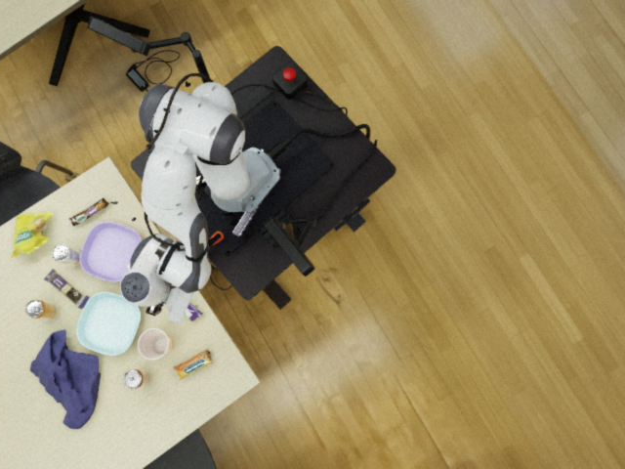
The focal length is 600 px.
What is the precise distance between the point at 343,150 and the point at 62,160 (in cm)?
150.2

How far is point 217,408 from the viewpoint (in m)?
1.857

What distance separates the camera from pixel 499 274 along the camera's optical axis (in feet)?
8.730

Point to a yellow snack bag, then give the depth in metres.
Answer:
(32,234), 1.894 metres

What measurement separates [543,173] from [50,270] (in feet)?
6.971

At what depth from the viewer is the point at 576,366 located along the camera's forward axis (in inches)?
101.43

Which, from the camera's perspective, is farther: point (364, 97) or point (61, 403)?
point (364, 97)

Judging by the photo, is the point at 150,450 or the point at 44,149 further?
the point at 44,149

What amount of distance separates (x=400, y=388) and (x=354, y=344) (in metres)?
0.272

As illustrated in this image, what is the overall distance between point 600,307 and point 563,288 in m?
0.175

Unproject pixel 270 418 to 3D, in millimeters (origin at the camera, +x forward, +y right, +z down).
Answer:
(2531, -180, 779)

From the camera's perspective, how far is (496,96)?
2.840 meters

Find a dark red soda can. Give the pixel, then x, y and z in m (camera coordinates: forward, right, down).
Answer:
(137, 382), at (1.775, -0.519, 0.438)

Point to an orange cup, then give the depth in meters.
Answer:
(153, 347), 1.890 meters

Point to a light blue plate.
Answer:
[109,334]

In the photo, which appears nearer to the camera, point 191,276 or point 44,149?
point 191,276

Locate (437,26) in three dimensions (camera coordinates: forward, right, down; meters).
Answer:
(2.917, 0.615, -1.016)

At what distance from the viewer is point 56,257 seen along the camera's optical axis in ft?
6.075

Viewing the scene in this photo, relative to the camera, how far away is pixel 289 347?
2593 millimetres

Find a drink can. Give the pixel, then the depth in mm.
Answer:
(63, 255), 1852 mm

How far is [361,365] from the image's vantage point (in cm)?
257.7

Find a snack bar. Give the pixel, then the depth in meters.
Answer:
(92,210), 1.954 meters

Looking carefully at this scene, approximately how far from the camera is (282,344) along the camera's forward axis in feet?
8.515
